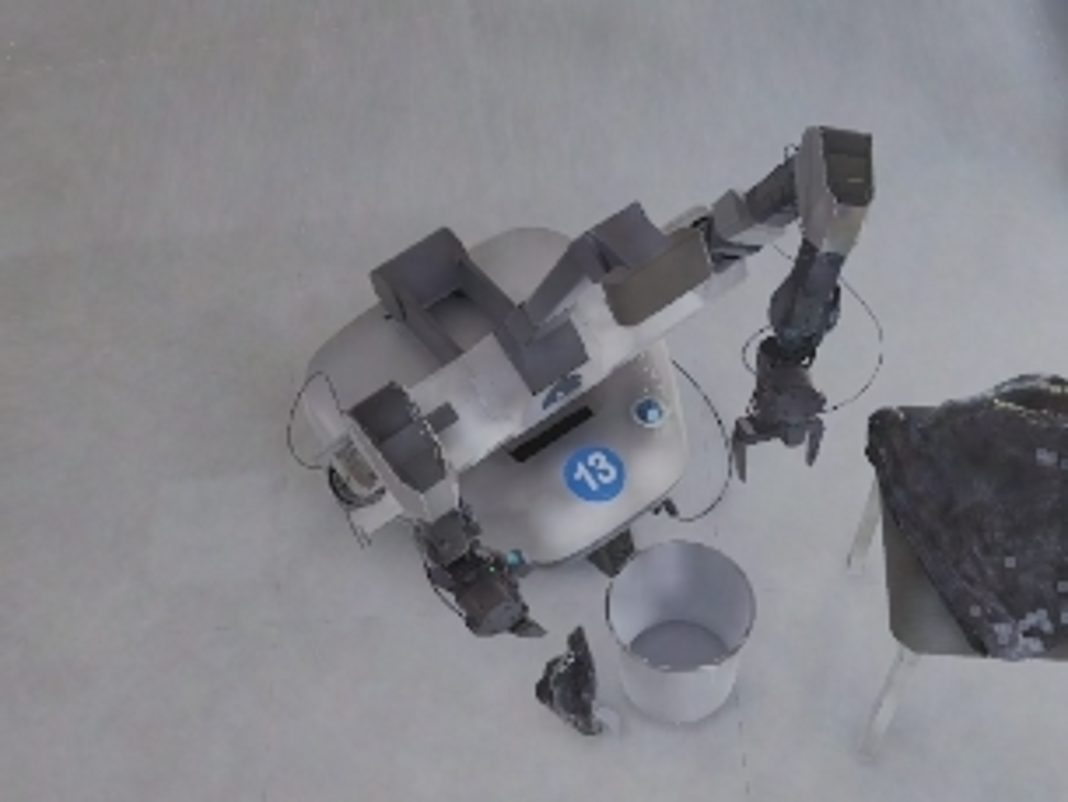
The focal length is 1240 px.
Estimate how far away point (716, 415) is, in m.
2.30
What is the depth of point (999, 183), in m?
2.47
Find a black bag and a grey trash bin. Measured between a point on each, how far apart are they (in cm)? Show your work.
Black bag: pixel (971, 478), depth ≈ 163.9 cm
Grey trash bin: pixel (684, 614), depth ≈ 211.0 cm
Gap in the image plane ≈ 34.5 cm
Depth gap = 211.0 - 163.9 = 47.1 cm
Total distance = √(gap in the image plane² + depth gap²) = √(34.5² + 47.1²) = 58.4 cm
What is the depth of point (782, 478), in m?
2.23
